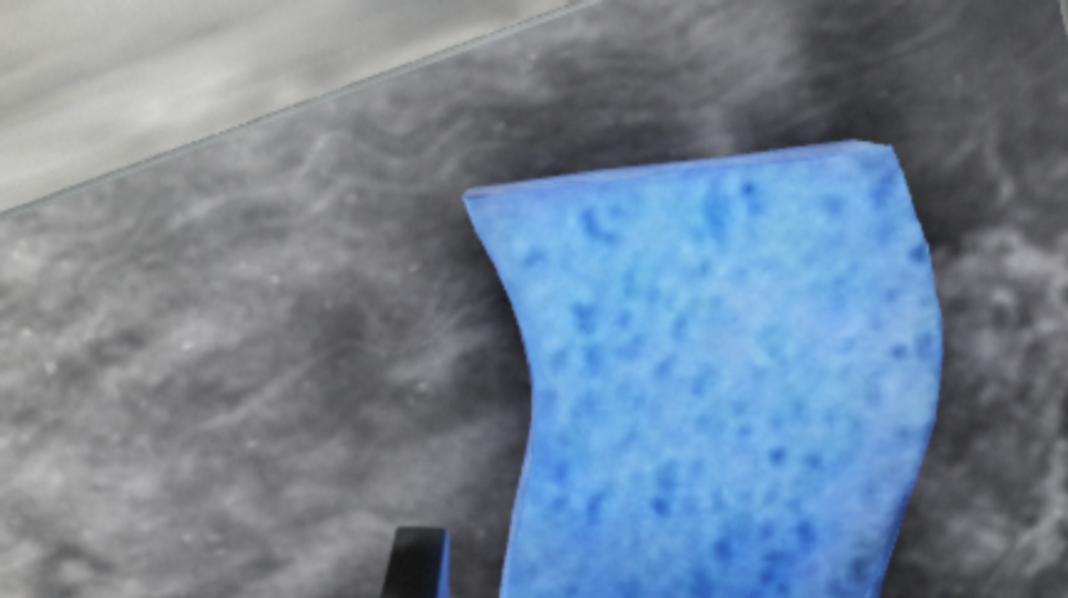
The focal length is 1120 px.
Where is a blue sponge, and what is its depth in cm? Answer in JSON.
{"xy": [719, 410], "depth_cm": 19.0}
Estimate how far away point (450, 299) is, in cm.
21.2
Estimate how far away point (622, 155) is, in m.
0.20
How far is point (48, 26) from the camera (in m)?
1.04
